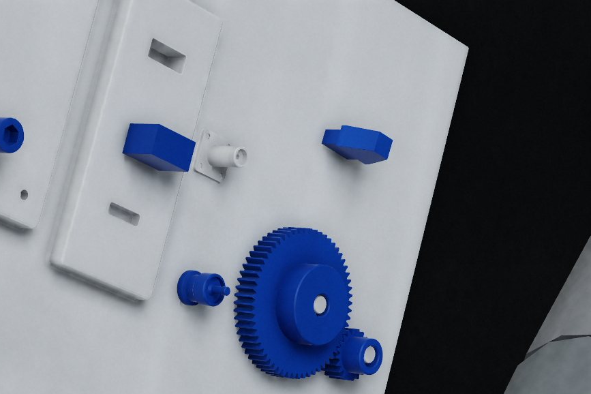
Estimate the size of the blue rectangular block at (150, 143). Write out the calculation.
Real size ≈ 2.7 cm
Edges: (127, 132), (190, 162)
Apparent size = √((190 − 127)² + (162 − 132)²) = 70 px
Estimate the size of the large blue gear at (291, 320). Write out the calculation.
Real size ≈ 6.2 cm
Edges: (288, 378), (297, 227)
Apparent size = √((297 − 288)² + (378 − 227)²) = 151 px
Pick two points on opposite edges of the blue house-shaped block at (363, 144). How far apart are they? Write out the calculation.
Real size ≈ 2.9 cm
Edges: (323, 134), (389, 152)
Apparent size = √((389 − 323)² + (152 − 134)²) = 68 px
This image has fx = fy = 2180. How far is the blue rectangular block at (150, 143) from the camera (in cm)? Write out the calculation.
Distance from the camera = focal length × real size / apparent size = 2180 × 2.7 / 70 = 84.1 cm
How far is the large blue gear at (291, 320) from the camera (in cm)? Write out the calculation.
Distance from the camera = focal length × real size / apparent size = 2180 × 6.2 / 151 = 89.5 cm
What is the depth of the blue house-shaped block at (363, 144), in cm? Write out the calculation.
Distance from the camera = focal length × real size / apparent size = 2180 × 2.9 / 68 = 93.0 cm
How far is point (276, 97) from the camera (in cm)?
89.8
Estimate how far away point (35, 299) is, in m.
0.815
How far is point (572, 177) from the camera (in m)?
1.059
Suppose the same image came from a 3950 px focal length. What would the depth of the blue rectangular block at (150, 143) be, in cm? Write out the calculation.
Distance from the camera = focal length × real size / apparent size = 3950 × 2.7 / 70 = 152.4 cm
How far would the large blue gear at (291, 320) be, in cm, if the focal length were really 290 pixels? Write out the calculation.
Distance from the camera = focal length × real size / apparent size = 290 × 6.2 / 151 = 11.9 cm
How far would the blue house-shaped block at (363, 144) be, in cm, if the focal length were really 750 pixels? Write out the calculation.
Distance from the camera = focal length × real size / apparent size = 750 × 2.9 / 68 = 32.0 cm
